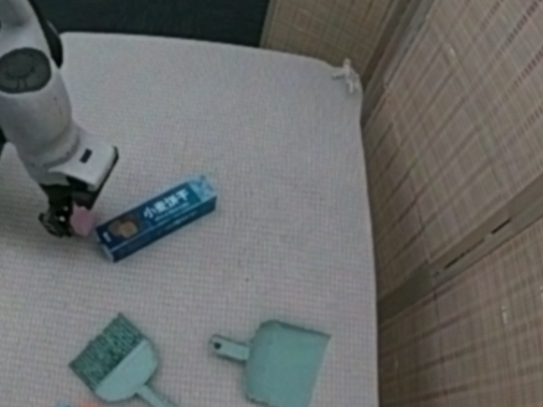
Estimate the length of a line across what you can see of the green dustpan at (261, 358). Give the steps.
Actual size ≈ 18.6 cm
Edges: (208, 342), (318, 376)
Size in the image = sqrt((318 - 208)^2 + (376 - 342)^2) = 115 px
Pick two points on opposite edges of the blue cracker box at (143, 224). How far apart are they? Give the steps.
Actual size ≈ 21.1 cm
Edges: (102, 246), (213, 189)
Size in the image = sqrt((213 - 102)^2 + (246 - 189)^2) = 125 px
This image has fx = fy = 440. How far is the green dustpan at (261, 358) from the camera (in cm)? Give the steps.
Depth = focal length * actual size / size in the image = 440 * 18.6 / 115 = 71.2 cm
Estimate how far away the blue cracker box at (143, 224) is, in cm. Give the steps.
Depth = focal length * actual size / size in the image = 440 * 21.1 / 125 = 74.3 cm
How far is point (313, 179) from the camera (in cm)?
84.9
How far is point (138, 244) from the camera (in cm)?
71.0
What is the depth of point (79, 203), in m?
0.547
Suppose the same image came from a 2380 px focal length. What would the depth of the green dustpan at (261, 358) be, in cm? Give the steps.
Depth = focal length * actual size / size in the image = 2380 * 18.6 / 115 = 384.9 cm
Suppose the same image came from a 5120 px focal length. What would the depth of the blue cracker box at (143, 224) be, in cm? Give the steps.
Depth = focal length * actual size / size in the image = 5120 * 21.1 / 125 = 864.3 cm
